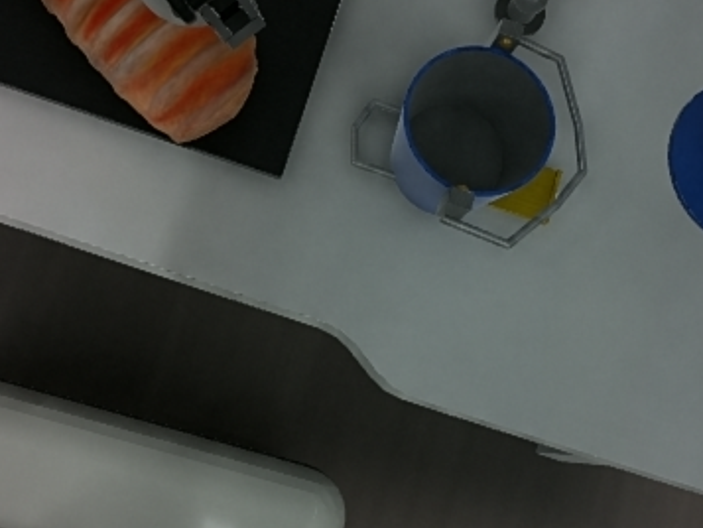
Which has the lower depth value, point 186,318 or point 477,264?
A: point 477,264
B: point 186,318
A
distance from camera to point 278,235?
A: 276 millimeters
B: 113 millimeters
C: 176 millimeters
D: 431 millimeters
D
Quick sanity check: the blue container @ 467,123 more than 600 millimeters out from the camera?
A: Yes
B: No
B
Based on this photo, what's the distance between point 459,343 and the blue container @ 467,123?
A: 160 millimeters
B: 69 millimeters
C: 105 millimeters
C
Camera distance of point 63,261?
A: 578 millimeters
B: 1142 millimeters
B
